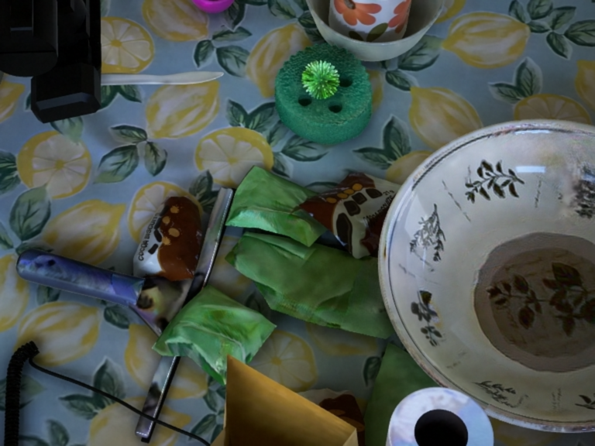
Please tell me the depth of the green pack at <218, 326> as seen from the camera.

approx. 1.90 meters

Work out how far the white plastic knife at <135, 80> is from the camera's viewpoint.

approx. 1.98 meters

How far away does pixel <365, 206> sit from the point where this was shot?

approx. 1.98 meters

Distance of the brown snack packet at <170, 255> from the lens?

approx. 1.93 meters

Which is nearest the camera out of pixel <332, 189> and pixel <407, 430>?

pixel <407, 430>

